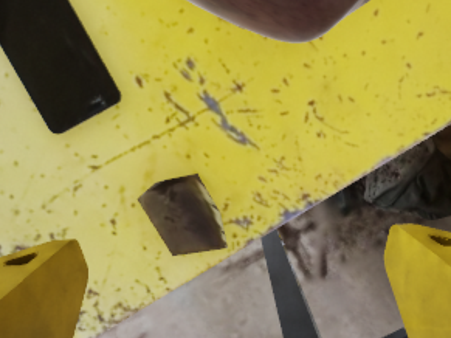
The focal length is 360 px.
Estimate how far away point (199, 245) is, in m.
0.312
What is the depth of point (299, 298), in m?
0.526
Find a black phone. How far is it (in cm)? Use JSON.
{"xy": [13, 3], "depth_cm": 30.6}
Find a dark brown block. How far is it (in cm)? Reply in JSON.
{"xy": [188, 228], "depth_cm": 30.3}
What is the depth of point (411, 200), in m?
0.817
